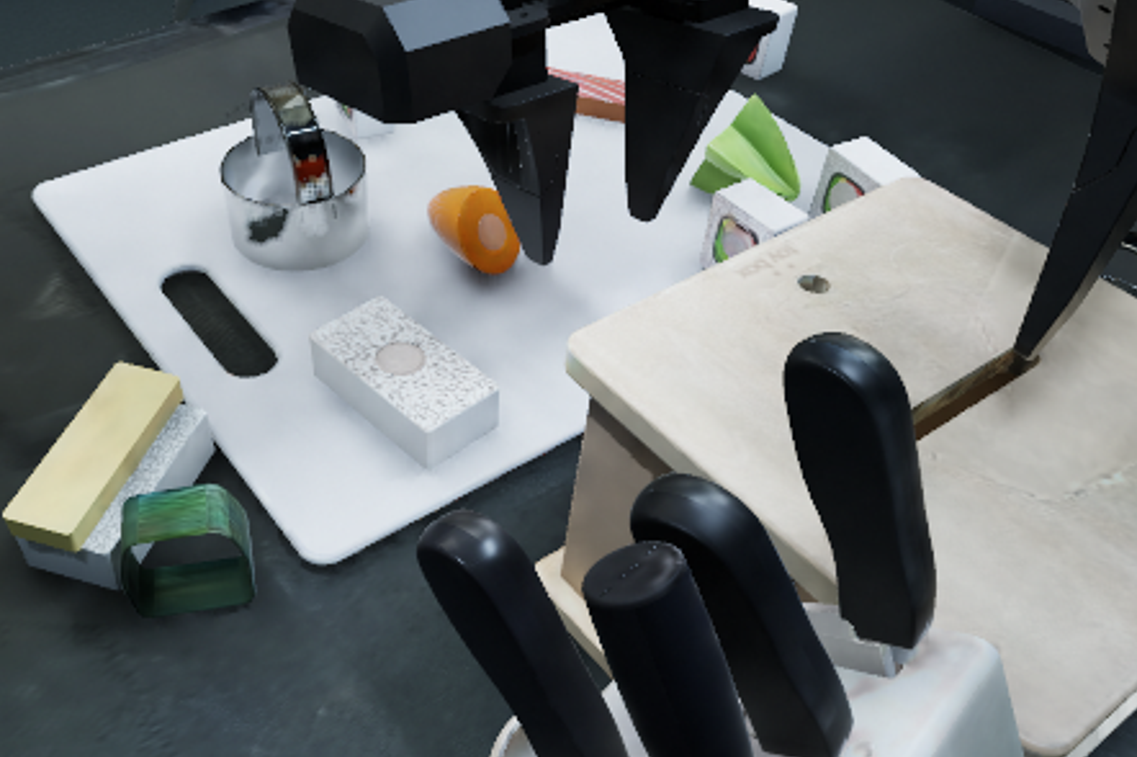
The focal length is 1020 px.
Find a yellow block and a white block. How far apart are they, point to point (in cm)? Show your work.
Yellow block: pixel (106, 426), depth ≈ 34.8 cm
White block: pixel (397, 392), depth ≈ 37.1 cm
Offset across the image ≈ 9.9 cm
Depth offset = 37.1 - 34.8 = 2.3 cm
Straight-line distance = sqrt(offset across the image^2 + depth offset^2) = sqrt(9.9^2 + 2.3^2) = 10.2 cm
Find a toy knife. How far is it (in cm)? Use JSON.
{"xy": [832, 395], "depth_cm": 15.7}
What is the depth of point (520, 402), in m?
0.40
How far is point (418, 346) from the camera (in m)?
0.39
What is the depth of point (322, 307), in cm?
43.5
